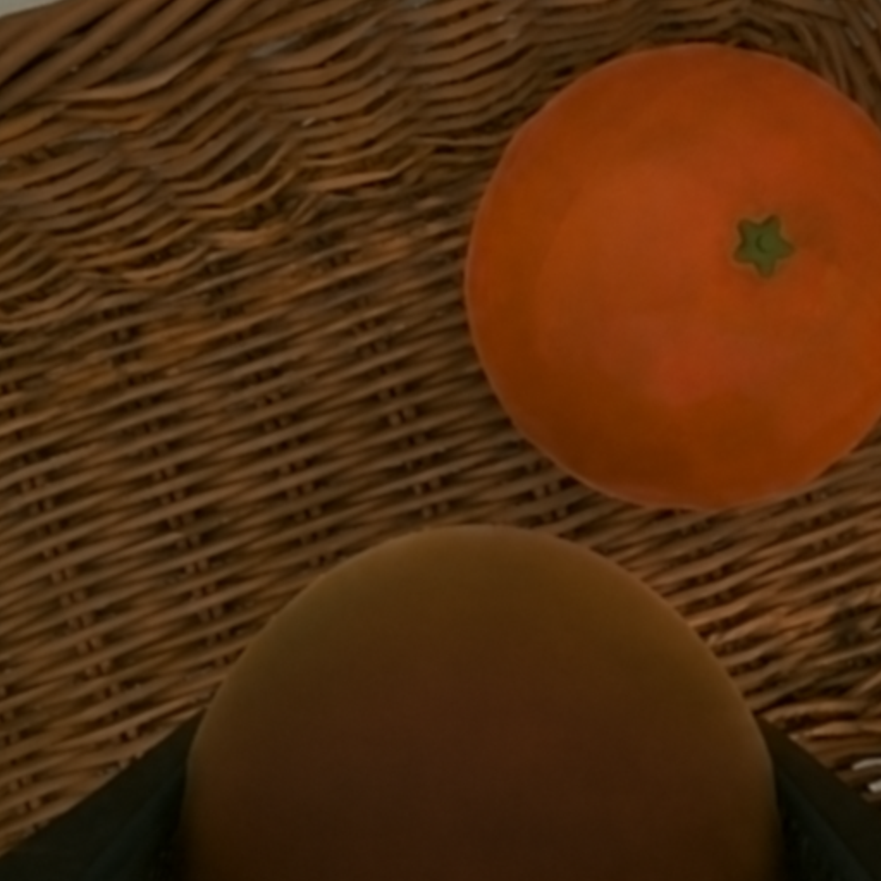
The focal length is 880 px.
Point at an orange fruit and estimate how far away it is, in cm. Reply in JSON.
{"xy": [723, 190], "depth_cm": 11.7}
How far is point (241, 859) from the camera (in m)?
0.078
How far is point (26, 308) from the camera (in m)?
0.173
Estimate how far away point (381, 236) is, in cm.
18.4
